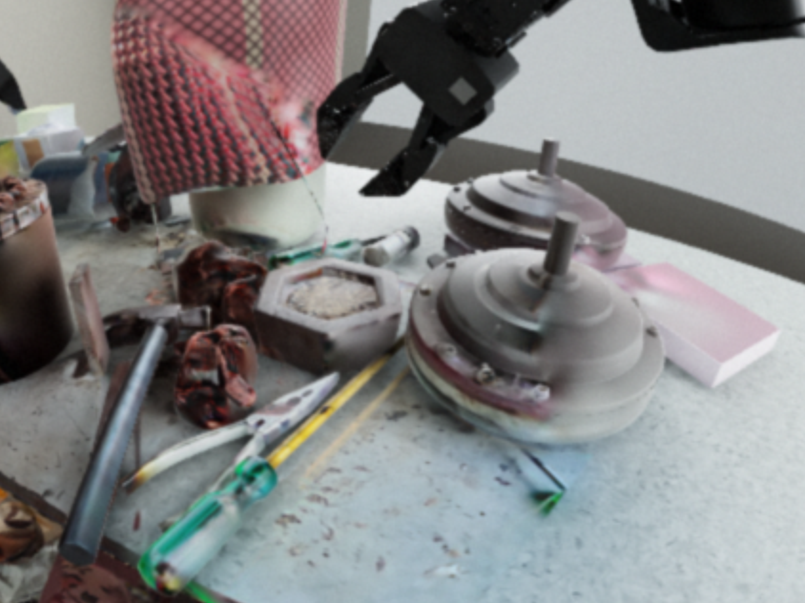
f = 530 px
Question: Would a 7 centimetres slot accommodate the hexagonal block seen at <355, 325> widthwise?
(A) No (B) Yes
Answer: (A) No

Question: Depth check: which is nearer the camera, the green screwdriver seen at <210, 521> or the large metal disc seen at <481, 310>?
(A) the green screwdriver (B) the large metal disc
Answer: (A) the green screwdriver

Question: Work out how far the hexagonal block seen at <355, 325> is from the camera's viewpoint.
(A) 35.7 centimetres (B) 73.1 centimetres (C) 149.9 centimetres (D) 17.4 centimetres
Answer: (A) 35.7 centimetres

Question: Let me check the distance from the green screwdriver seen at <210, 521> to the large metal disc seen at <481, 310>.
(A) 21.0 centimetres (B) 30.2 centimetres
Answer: (A) 21.0 centimetres

